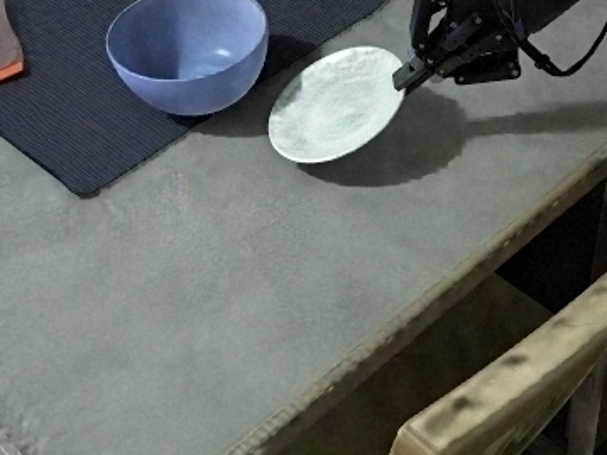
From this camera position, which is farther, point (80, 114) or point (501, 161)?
point (80, 114)

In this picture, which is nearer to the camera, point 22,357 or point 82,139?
point 22,357

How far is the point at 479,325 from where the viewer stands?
1.130 m

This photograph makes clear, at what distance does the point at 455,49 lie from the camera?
85.7 centimetres

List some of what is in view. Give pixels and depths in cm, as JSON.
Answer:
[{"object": "white plate", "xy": [303, 119], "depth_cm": 91.8}, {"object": "chair", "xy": [452, 422], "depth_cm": 55.0}, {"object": "blue bowl", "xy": [156, 54], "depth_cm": 100.3}]

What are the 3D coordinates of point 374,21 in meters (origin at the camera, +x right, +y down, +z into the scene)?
(0.076, -0.220, 1.047)

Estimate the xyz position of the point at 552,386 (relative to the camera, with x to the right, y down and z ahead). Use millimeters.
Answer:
(158, 102, 612)

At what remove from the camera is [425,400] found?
3.518ft

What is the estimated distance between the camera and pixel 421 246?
0.826 m

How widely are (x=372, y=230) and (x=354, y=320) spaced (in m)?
0.097

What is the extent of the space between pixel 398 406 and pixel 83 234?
1.307 ft

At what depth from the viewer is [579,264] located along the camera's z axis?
174.5 cm

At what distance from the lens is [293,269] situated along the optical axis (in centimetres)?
82.5

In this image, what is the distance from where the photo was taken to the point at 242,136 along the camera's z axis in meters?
0.945

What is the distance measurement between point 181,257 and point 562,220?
1140 millimetres

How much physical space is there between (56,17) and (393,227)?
1.590ft

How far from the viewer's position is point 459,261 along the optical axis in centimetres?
81.0
